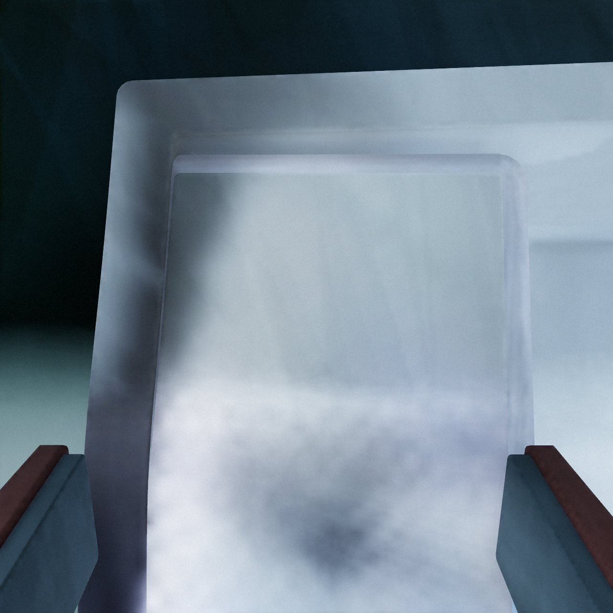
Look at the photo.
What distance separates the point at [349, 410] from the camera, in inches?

5.1 in

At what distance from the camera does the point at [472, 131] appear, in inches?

5.6 in

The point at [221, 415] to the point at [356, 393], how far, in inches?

1.1 in

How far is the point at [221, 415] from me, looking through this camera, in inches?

5.2 in

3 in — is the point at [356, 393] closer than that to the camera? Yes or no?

no

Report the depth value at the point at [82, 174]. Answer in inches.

10.5 in

